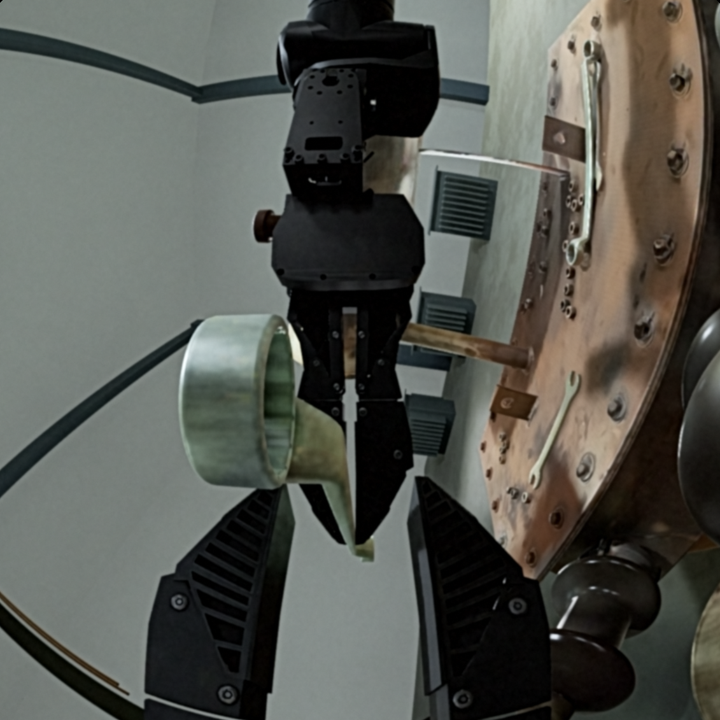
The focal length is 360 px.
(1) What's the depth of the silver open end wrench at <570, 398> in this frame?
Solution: ~33.8 centimetres.
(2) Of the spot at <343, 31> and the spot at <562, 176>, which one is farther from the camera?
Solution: The spot at <562, 176>.
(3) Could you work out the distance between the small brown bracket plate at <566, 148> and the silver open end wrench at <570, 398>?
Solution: ~28.7 centimetres.
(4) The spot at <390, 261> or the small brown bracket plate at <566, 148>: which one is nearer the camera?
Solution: The spot at <390, 261>.
